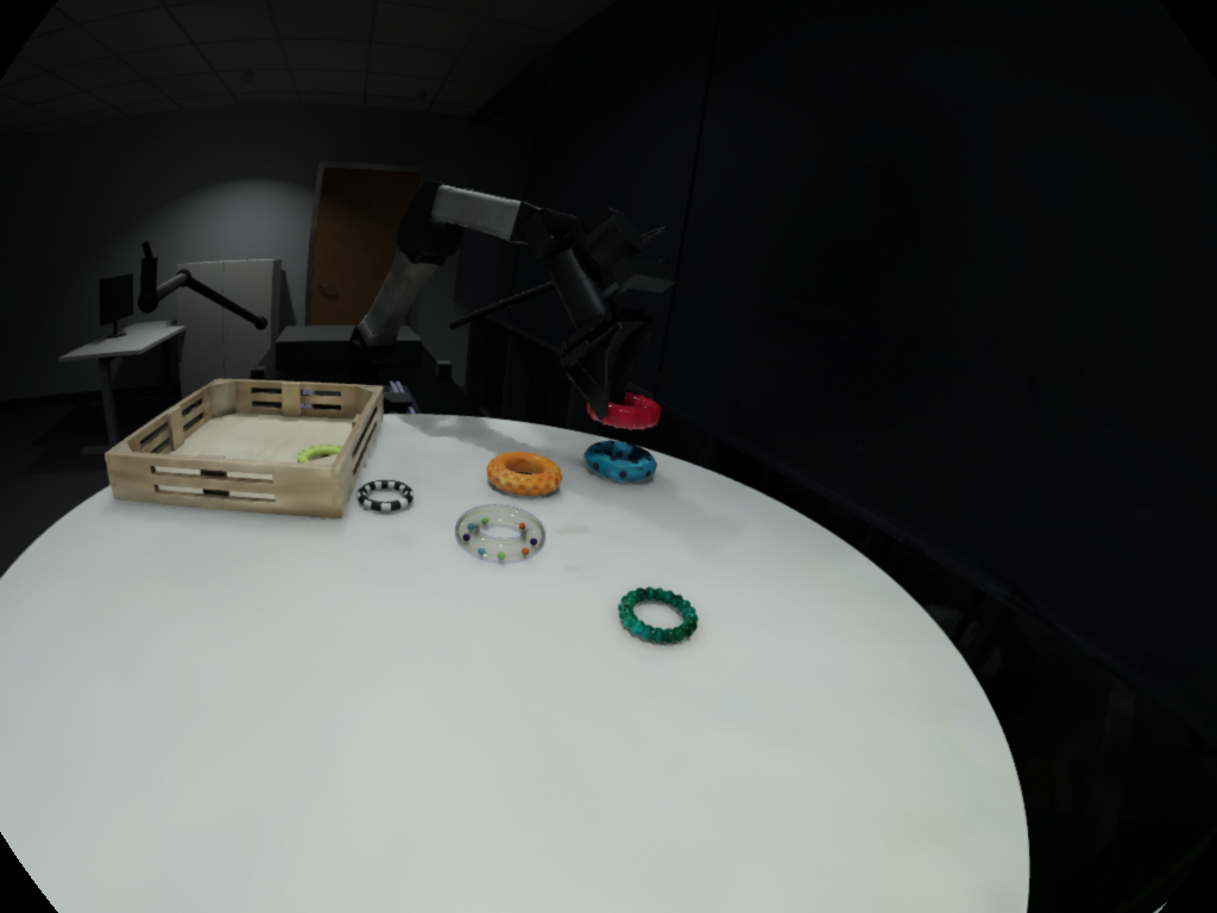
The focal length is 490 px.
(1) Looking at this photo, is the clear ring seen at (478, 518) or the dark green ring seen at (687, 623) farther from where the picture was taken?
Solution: the clear ring
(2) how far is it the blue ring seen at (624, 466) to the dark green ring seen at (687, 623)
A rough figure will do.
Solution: 0.28 metres
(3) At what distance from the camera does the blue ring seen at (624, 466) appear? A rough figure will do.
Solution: 0.62 metres
